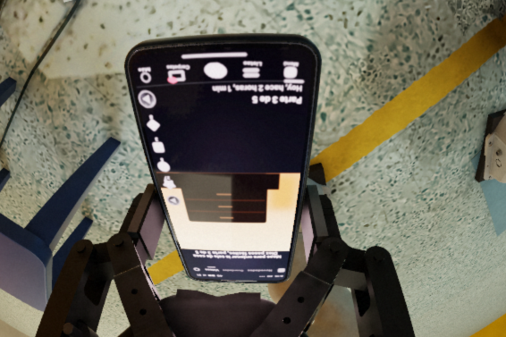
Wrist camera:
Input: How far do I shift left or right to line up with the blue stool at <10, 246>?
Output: Left 0.311 meters
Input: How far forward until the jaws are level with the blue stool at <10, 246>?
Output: Approx. 0.019 meters
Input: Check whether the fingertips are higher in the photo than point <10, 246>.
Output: Yes
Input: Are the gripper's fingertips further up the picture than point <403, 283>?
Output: Yes
